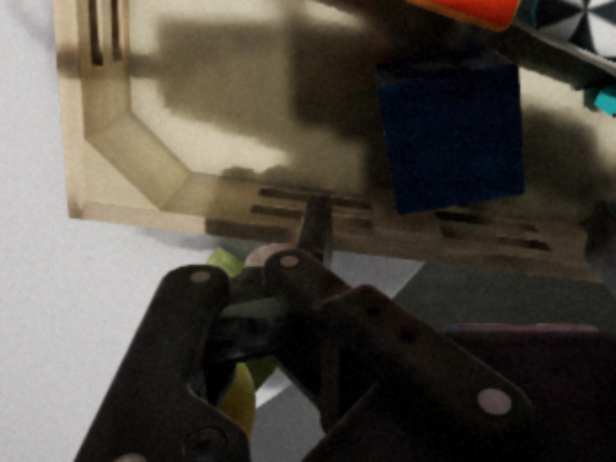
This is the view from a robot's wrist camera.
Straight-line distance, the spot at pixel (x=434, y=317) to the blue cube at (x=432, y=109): 41.5 inches.
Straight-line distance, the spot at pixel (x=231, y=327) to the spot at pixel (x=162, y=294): 0.6 inches.
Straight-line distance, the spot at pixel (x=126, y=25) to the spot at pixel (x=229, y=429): 8.4 inches.
